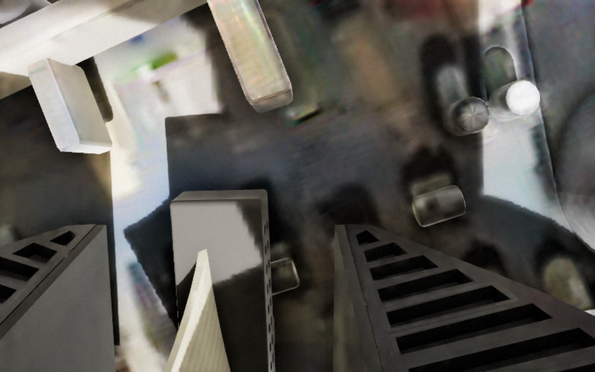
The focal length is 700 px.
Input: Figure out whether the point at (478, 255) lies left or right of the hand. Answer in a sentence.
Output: The answer is right.
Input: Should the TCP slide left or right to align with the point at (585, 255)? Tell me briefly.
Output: Right, that's it.
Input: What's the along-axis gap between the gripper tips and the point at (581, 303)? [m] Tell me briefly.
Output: Looks like 0.014 metres.
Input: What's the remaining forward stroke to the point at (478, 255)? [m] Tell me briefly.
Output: Approximately 0.016 metres.
